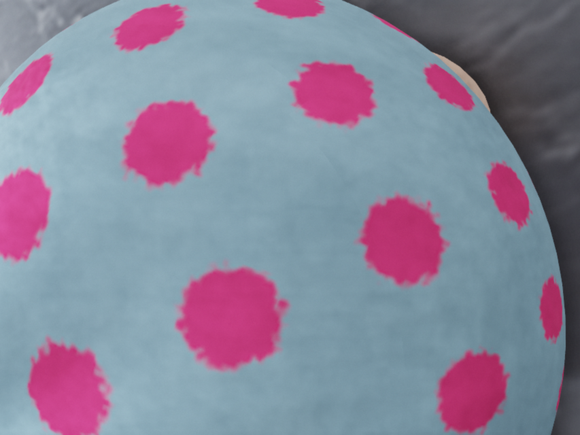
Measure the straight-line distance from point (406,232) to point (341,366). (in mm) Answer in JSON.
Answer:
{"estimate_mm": 14}
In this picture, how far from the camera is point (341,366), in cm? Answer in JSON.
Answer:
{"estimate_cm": 7.4}
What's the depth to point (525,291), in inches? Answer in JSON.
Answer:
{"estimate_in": 3.3}
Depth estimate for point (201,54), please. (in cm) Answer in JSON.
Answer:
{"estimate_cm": 8.3}
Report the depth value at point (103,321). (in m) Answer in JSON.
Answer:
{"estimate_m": 0.077}
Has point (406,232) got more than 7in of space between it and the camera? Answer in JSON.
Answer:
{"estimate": false}
